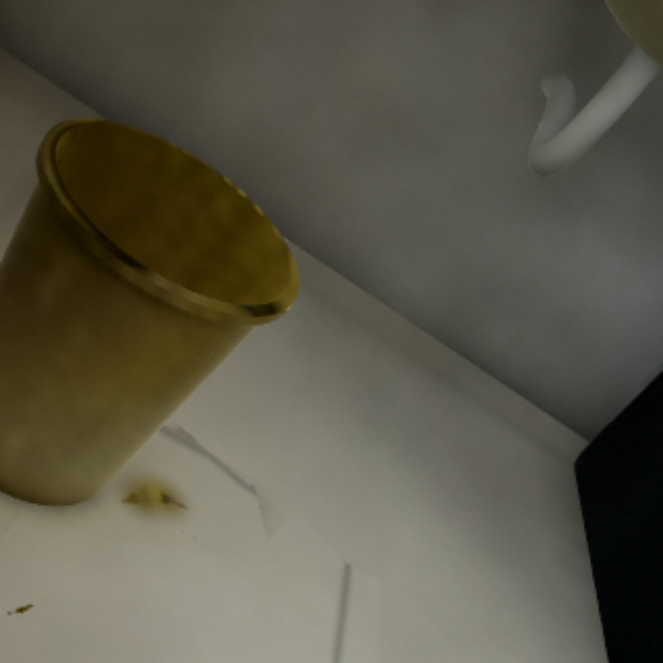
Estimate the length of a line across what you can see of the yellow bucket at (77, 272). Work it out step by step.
Actual size ≈ 20.4 cm
Edges: (12, 236), (182, 406)
Size in the image = √((182 - 12)² + (406 - 236)²) = 240 px
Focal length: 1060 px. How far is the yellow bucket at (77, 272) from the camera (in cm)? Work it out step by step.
Depth = focal length · actual size / size in the image = 1060 · 20.4 / 240 = 90.1 cm
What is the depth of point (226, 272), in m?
1.029
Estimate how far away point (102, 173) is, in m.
0.987
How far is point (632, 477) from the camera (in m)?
1.580
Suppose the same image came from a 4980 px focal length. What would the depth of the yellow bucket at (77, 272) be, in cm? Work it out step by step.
Depth = focal length · actual size / size in the image = 4980 · 20.4 / 240 = 423.3 cm
